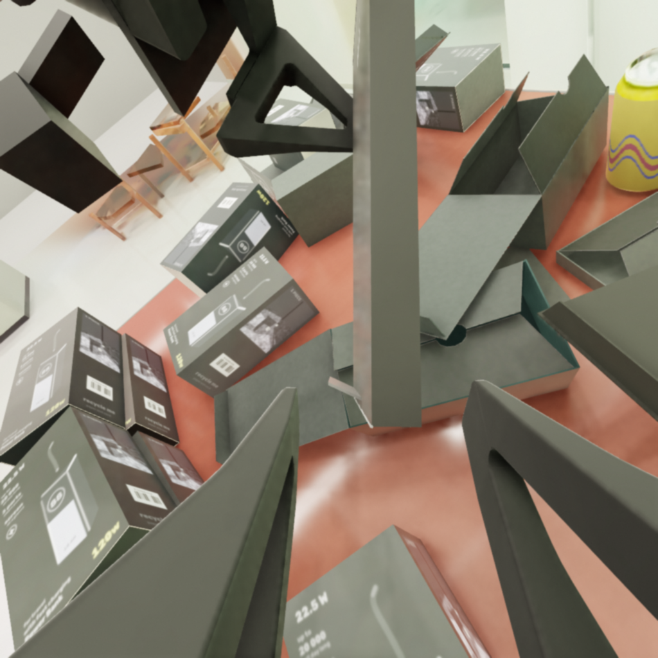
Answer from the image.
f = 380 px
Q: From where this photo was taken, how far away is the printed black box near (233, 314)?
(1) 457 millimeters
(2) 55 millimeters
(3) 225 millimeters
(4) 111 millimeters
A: (1) 457 millimeters
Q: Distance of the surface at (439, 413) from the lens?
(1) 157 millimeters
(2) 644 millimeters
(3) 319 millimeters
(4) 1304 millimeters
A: (3) 319 millimeters
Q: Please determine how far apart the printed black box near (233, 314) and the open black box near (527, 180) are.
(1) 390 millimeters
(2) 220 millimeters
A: (1) 390 millimeters
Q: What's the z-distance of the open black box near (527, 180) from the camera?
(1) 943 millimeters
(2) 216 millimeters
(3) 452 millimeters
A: (3) 452 millimeters
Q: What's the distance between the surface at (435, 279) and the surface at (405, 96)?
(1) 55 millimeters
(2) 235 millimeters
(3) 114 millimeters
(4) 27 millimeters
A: (2) 235 millimeters
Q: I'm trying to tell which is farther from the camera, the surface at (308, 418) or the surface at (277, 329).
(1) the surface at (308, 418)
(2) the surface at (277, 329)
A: (2) the surface at (277, 329)
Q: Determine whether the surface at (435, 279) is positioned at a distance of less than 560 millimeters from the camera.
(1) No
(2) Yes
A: (2) Yes
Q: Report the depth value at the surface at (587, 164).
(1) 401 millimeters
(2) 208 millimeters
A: (1) 401 millimeters
